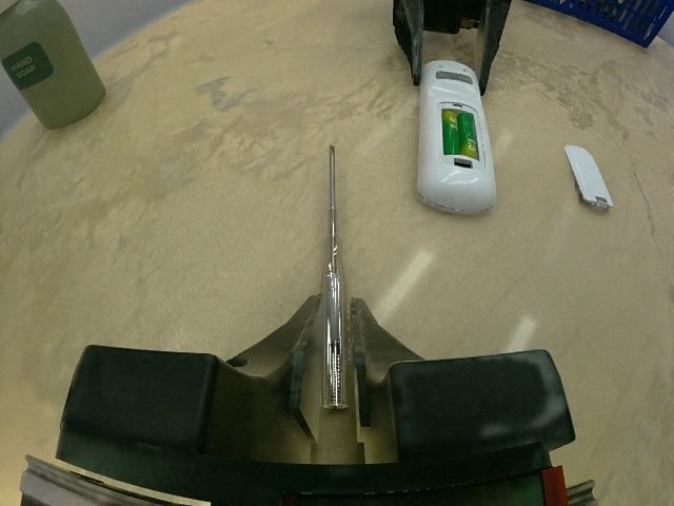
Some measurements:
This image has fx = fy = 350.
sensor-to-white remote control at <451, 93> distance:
8.4 inches.
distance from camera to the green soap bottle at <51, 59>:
7.6 inches.
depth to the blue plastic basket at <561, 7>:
13.8 inches.
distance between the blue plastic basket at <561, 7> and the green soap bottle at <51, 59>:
25.2 inches.
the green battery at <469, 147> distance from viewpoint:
7.2 inches.
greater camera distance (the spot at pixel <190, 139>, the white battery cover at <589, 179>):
The spot at pixel <190, 139>.
